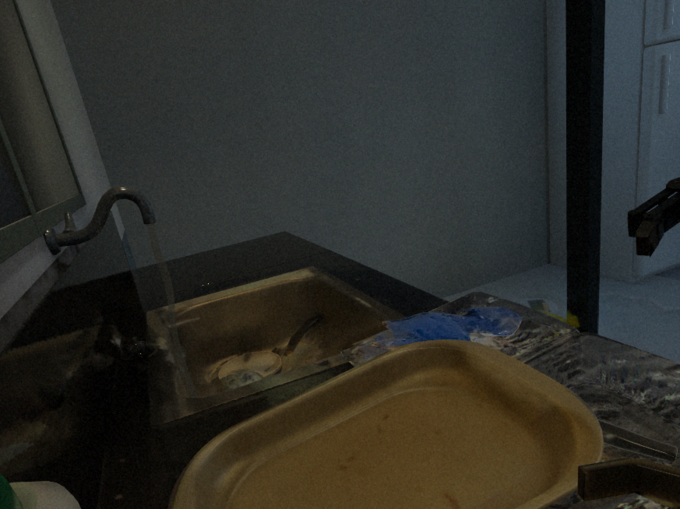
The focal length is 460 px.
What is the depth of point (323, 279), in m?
1.013
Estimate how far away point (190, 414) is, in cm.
58.3
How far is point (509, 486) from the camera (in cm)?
33.8
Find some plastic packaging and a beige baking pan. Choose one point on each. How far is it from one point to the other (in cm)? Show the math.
Plastic packaging: at (509, 324), depth: about 54.4 cm
Beige baking pan: at (489, 459), depth: about 36.5 cm
Offset across the image: about 13.9 cm
Depth offset = 54.4 - 36.5 = 17.9 cm
Straight-line distance = sqrt(offset across the image^2 + depth offset^2) = sqrt(13.9^2 + 17.9^2) = 22.7 cm
